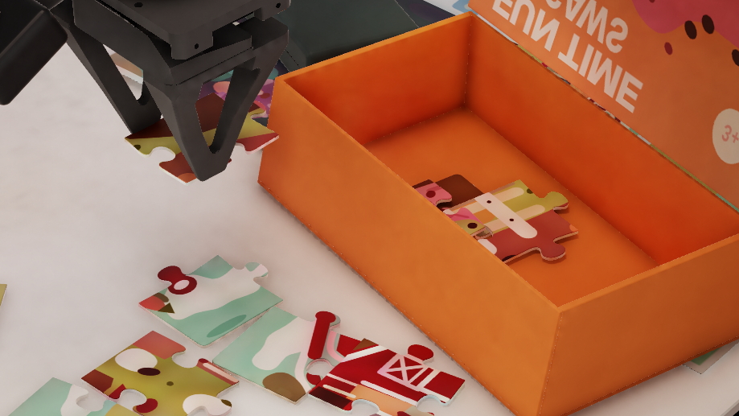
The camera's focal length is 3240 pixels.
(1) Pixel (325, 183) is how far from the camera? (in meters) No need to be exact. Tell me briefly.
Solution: Pixel (325, 183) appears at a camera distance of 1.5 m.
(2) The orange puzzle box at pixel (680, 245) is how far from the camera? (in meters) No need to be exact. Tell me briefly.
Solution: The orange puzzle box at pixel (680, 245) appears at a camera distance of 1.5 m.
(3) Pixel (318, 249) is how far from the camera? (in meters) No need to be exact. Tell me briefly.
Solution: Pixel (318, 249) appears at a camera distance of 1.5 m.
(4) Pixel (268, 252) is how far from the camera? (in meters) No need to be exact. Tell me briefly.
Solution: Pixel (268, 252) appears at a camera distance of 1.5 m.
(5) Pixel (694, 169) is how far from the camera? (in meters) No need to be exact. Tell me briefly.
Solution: Pixel (694, 169) appears at a camera distance of 1.5 m.
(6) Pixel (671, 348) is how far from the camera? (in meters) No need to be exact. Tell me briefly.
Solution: Pixel (671, 348) appears at a camera distance of 1.4 m.
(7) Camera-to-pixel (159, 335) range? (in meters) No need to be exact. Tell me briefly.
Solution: In camera coordinates, pixel (159, 335) has a depth of 1.5 m.
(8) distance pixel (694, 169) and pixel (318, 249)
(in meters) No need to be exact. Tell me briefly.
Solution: distance from pixel (694, 169) to pixel (318, 249) is roughly 0.2 m
